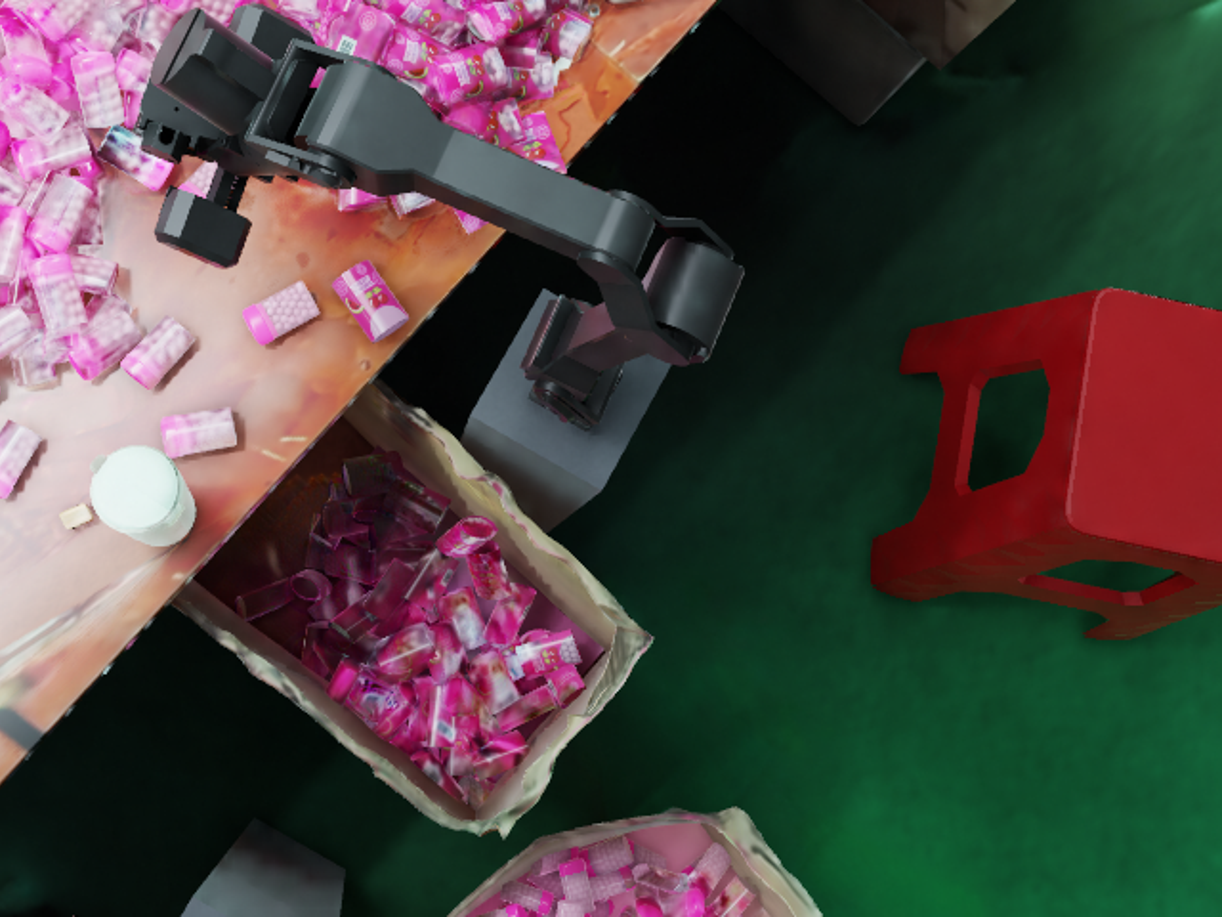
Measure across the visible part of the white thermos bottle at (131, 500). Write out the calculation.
True size: about 7.0 cm
Opposite edges: (99, 517), (181, 476)
Size in pixels = sqrt((181 - 99)^2 + (517 - 476)^2) = 92 px
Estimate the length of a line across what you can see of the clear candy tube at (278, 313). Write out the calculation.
True size: about 6.3 cm
Opposite edges: (250, 329), (311, 295)
Size in pixels = sqrt((311 - 250)^2 + (329 - 295)^2) = 70 px
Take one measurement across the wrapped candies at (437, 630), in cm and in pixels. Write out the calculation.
True size: about 34.5 cm
Opposite edges: (311, 530), (545, 717)
Size in pixels = sqrt((545 - 311)^2 + (717 - 530)^2) = 300 px
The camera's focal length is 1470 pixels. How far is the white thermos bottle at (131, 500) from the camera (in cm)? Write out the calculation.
Depth = focal length * true size / size in pixels = 1470 * 7.0 / 92 = 111.8 cm
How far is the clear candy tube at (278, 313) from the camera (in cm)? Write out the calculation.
Depth = focal length * true size / size in pixels = 1470 * 6.3 / 70 = 132.3 cm
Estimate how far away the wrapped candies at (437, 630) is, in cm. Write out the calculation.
Depth = focal length * true size / size in pixels = 1470 * 34.5 / 300 = 169.1 cm
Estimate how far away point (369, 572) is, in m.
1.71
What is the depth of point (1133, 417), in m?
1.65
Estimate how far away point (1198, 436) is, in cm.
165.3
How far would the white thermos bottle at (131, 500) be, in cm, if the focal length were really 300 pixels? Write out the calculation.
Depth = focal length * true size / size in pixels = 300 * 7.0 / 92 = 22.8 cm
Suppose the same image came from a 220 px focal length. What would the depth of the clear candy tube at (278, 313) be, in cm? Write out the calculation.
Depth = focal length * true size / size in pixels = 220 * 6.3 / 70 = 19.8 cm
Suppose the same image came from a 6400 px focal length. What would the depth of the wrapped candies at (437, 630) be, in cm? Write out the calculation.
Depth = focal length * true size / size in pixels = 6400 * 34.5 / 300 = 736.0 cm
